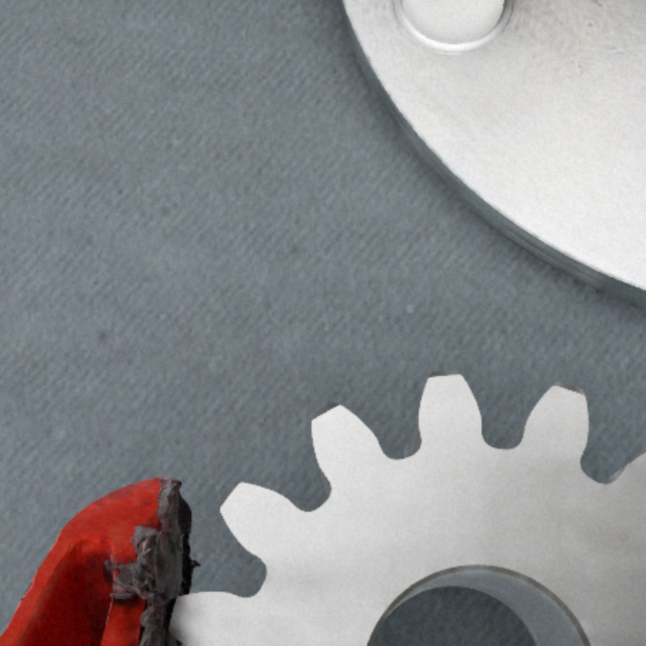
Along the camera's viewing axis, pixel (535, 0) is 18.0 cm out.
Between pixel (126, 340) and pixel (448, 295), the distance is 4.6 cm.
Pixel (150, 265) has a depth from the camera of 18.1 cm.
The actual distance between pixel (209, 495) and pixel (350, 96) is close to 6.3 cm.
Pixel (350, 96) sits 18.6 cm from the camera.
